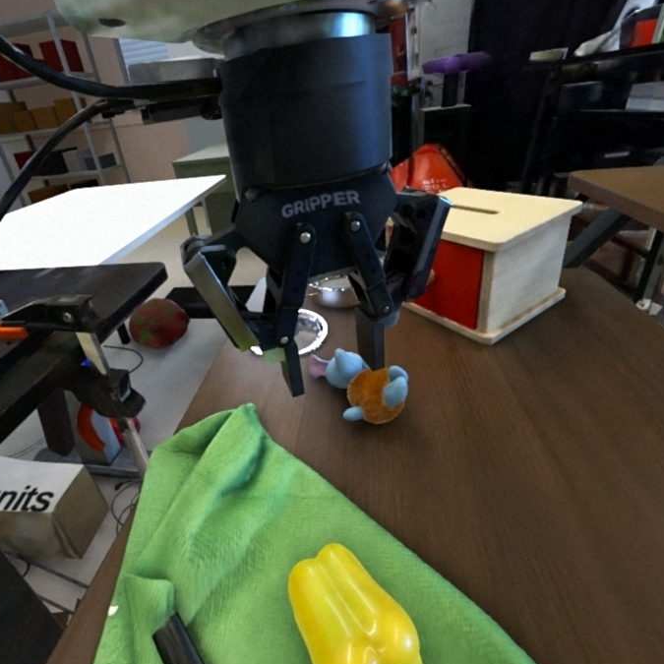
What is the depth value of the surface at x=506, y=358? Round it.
From where the picture was taken, the surface at x=506, y=358 is about 38 cm away.
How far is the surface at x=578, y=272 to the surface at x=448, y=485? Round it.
The surface at x=578, y=272 and the surface at x=448, y=485 are 38 cm apart.
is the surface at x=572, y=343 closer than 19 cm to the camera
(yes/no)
No.
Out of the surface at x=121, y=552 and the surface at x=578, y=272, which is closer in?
Looking at the surface at x=121, y=552 and the surface at x=578, y=272, what sits nearer the lens is the surface at x=121, y=552.
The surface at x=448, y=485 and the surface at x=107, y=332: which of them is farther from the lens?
Out of the surface at x=448, y=485 and the surface at x=107, y=332, the one further from the camera is the surface at x=107, y=332.
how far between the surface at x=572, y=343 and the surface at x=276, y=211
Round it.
In the real scene, the surface at x=572, y=343 and the surface at x=276, y=211 are separated by 35 cm, point to point.
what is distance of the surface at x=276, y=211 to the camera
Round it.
Relative to the camera, the surface at x=276, y=211 sits at a depth of 16 cm.
